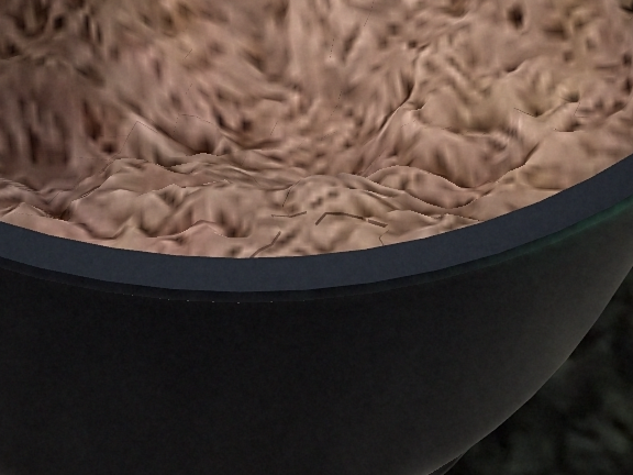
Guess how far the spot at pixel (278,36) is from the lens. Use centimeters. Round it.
Approximately 50 centimetres
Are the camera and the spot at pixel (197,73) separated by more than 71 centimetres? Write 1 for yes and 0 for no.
0
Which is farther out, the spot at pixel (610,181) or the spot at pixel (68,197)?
The spot at pixel (68,197)
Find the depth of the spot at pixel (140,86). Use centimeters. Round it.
Approximately 49 centimetres
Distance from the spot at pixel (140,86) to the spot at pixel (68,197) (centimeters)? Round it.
Approximately 3 centimetres
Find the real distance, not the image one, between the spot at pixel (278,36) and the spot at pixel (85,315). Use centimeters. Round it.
Approximately 16 centimetres
